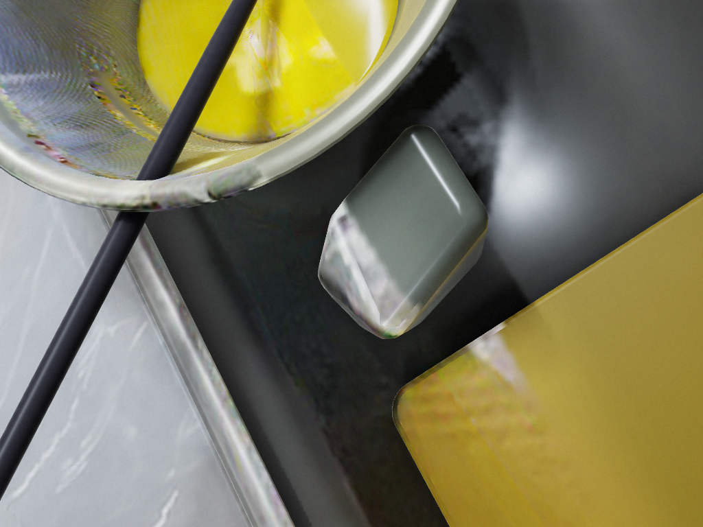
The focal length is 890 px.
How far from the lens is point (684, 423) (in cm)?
22.8

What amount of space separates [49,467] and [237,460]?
0.081 meters

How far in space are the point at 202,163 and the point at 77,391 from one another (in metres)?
0.093

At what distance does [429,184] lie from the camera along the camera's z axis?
0.733 feet

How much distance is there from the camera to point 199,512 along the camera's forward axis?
0.892ft

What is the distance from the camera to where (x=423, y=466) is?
0.245 metres

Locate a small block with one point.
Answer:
(389, 215)

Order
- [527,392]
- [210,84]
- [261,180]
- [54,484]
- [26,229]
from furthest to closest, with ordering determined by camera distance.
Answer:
1. [26,229]
2. [54,484]
3. [210,84]
4. [527,392]
5. [261,180]

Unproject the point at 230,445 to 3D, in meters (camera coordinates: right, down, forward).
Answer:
(-0.034, 0.051, 0.248)

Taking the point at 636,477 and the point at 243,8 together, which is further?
the point at 243,8

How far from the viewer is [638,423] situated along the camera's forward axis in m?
0.231

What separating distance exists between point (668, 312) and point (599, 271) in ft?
0.068

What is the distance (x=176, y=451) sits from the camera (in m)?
0.279

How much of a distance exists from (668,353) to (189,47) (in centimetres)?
18.5

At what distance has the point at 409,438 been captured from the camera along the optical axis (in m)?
0.247

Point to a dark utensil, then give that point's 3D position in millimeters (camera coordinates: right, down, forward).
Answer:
(85,311), at (-66, 12, 219)

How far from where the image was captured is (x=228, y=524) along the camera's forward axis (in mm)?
268

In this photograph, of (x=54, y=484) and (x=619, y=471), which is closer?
(x=619, y=471)

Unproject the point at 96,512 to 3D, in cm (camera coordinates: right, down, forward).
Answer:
(-8.1, 7.9, 28.2)
